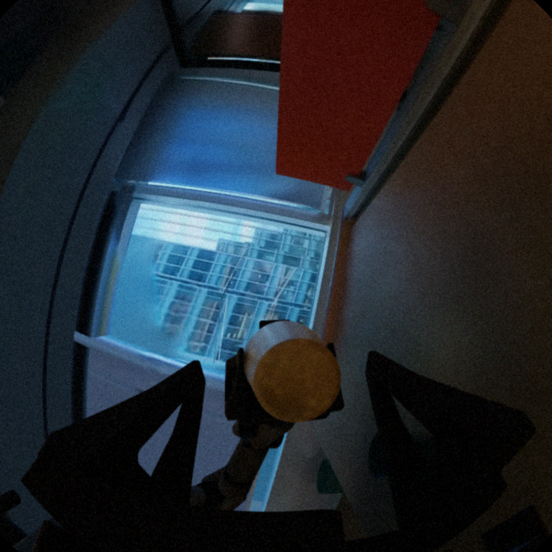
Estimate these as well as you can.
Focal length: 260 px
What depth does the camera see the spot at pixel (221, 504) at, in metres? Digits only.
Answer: 0.395
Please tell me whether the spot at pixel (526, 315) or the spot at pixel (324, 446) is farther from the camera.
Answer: spot at pixel (324, 446)
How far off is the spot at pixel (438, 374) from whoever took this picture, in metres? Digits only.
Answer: 0.329
